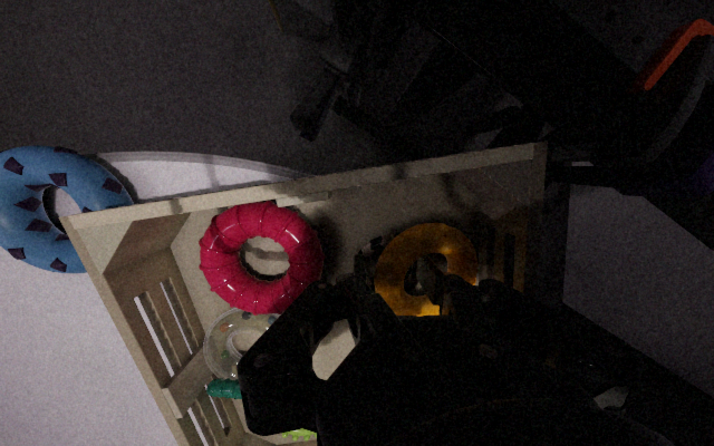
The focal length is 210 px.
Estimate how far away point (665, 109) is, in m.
0.122
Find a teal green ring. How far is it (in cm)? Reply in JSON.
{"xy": [215, 388], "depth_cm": 17.1}
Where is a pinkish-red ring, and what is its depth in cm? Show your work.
Location: (231, 282)
Opposite edges: (215, 292), (302, 217)
Apparent span = sqrt((302 - 215)**2 + (292 - 217)**2) = 115 px
Physical span ~ 8.9 cm
Distance = focal length * physical span / apparent span = 210 * 8.9 / 115 = 16.3 cm
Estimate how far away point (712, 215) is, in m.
0.184
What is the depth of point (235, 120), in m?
1.117
